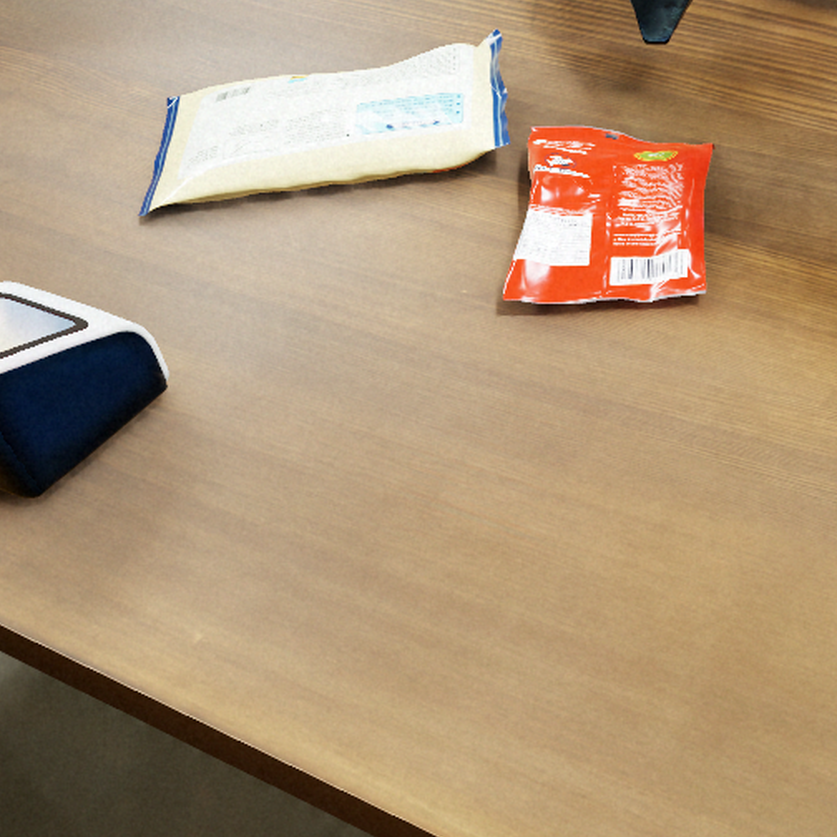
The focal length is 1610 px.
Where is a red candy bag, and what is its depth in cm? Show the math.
Location: (588, 249)
Opposite edges: (528, 212), (704, 224)
Apparent size = sqrt((704 - 528)^2 + (224 - 212)^2) = 176 px
Physical size: about 9.6 cm
Distance = focal length * physical size / apparent size = 1610 * 9.6 / 176 = 87.8 cm
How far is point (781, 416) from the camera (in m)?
0.774
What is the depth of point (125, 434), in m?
0.813
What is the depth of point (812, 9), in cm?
108.4
